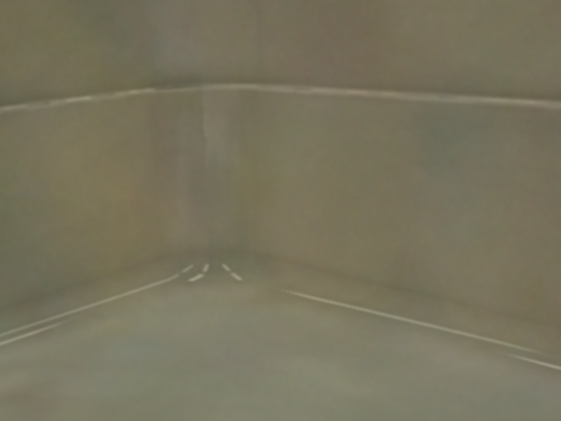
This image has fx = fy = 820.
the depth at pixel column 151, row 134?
17.7 cm.
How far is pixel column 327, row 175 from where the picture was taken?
16.8 cm.
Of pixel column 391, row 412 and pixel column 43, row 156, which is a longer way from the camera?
Pixel column 43, row 156.
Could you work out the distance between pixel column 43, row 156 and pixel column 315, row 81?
5.7 cm.
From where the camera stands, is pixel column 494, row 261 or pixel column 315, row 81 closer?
Pixel column 494, row 261.
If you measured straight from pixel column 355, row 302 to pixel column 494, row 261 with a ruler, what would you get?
3.1 cm.
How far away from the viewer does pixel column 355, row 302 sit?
16.5 cm.
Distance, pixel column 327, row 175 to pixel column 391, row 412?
5.8 cm.
